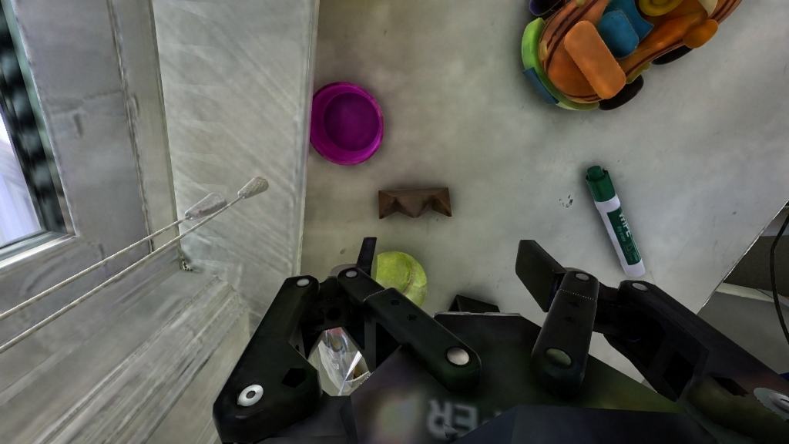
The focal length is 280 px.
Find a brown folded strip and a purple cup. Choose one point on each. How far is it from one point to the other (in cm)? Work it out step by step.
Brown folded strip: pixel (440, 200), depth ≈ 24.3 cm
Purple cup: pixel (338, 112), depth ≈ 23.5 cm
Gap in the image plane ≈ 11.1 cm
Depth gap = 24.3 − 23.5 = 0.8 cm
Total distance = √(gap in the image plane² + depth gap²) = √(11.1² + 0.8²) = 11.1 cm
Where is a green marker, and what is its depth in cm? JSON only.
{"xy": [611, 216], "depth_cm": 24.8}
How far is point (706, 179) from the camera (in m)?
0.249
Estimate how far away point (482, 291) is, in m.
0.304
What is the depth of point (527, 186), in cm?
25.7
